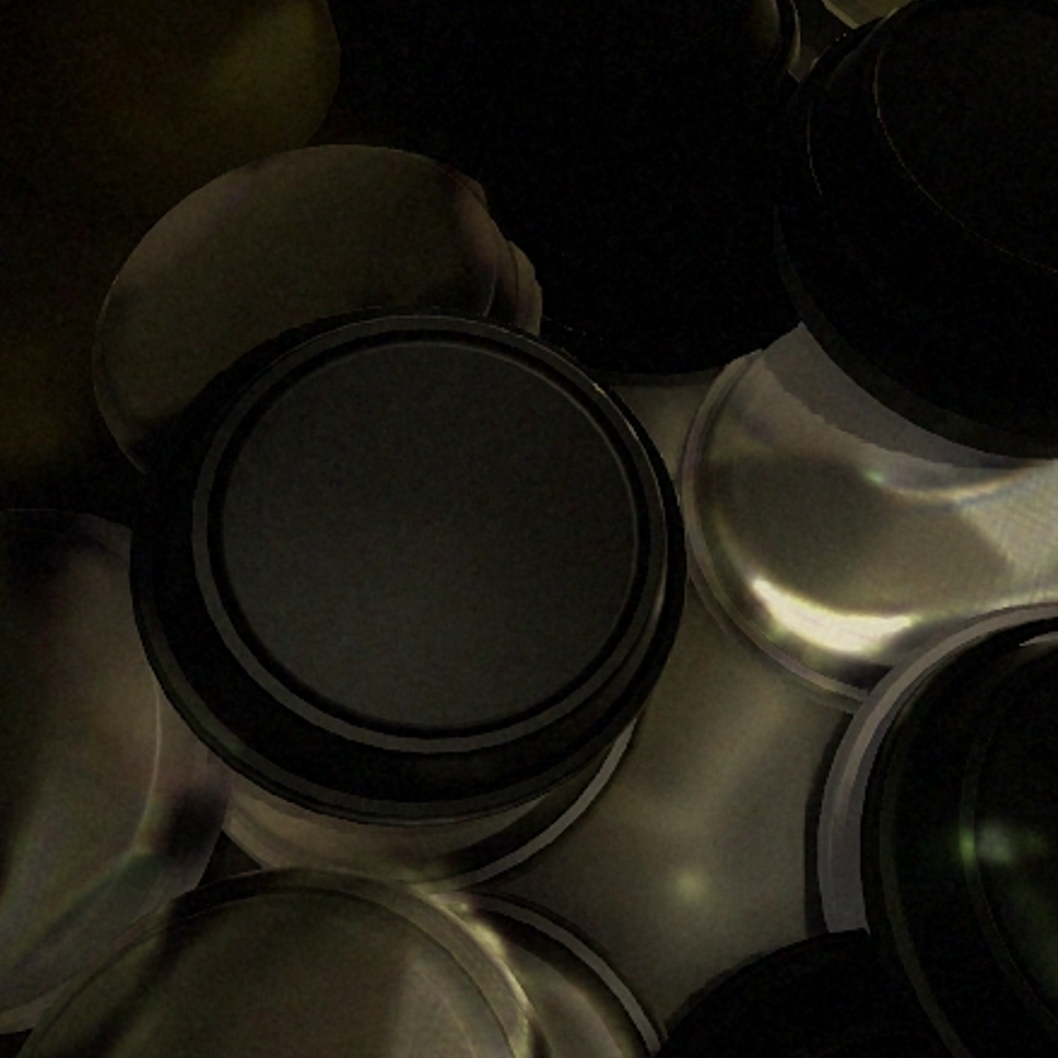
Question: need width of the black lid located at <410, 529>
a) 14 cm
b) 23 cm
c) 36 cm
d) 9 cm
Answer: d)

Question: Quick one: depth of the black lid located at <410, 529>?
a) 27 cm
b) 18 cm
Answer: b)

